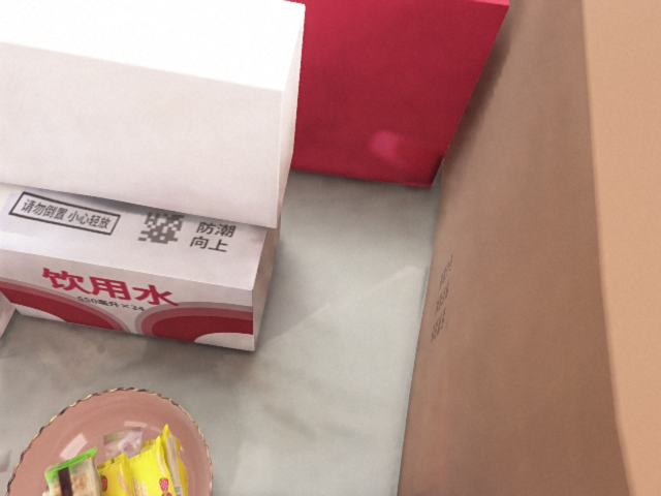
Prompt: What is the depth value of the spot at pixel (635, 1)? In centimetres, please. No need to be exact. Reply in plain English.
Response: The spot at pixel (635, 1) lies at roughly 45 cm from the camera.

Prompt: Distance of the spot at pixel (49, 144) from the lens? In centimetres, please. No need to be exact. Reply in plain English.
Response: Seen from the camera, the spot at pixel (49, 144) lies at a depth of 55 cm.

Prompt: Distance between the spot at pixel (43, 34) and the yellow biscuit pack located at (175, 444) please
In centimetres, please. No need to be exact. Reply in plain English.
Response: The distance of the spot at pixel (43, 34) from the yellow biscuit pack located at (175, 444) is about 47 cm.

